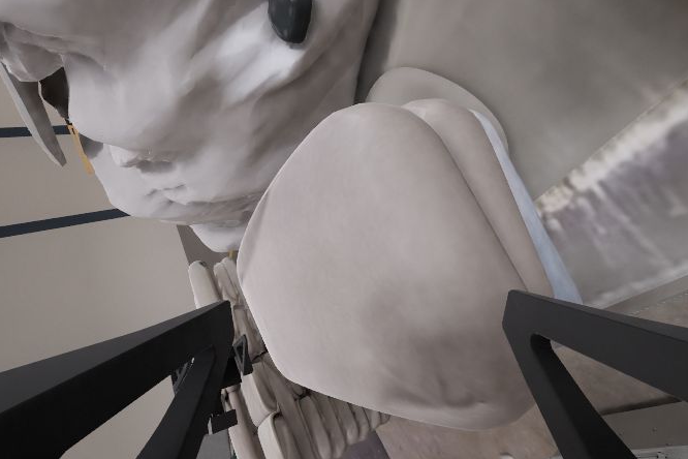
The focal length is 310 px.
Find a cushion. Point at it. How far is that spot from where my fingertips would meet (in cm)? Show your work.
Where the fingertips would meet: at (369, 312), depth ~ 10.1 cm
Cushion: at (391, 244), depth ~ 16.8 cm
Forward = object depth - fingertip depth = 16.8 - 10.1 = 6.7 cm
Right of the fingertips ~ 1.7 cm
Down from the fingertips ~ -1.9 cm
Straight-line distance = sqrt(forward**2 + right**2 + down**2) = sqrt(6.7**2 + 1.7**2 + (-1.9)**2) = 7.2 cm
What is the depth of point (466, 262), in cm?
15.8
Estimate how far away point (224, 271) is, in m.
1.291
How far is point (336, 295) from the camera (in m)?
0.217
